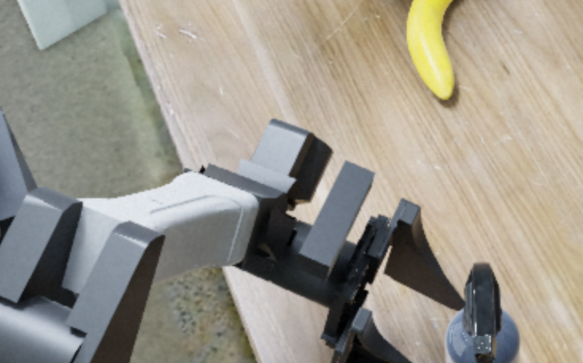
- the surface at (304, 53) depth from viewpoint: 1.52 m
- the surface at (126, 167) depth from viewpoint: 2.53 m
- the surface at (248, 281) depth from viewpoint: 1.39 m
- the surface at (431, 130) depth from viewpoint: 1.46 m
- the surface at (97, 189) depth from viewpoint: 2.51 m
- the surface at (208, 173) depth from viewpoint: 1.15 m
- estimated 3D distance, the surface at (97, 189) to the surface at (208, 173): 1.39 m
- distance from camera to the surface at (45, 260): 0.95 m
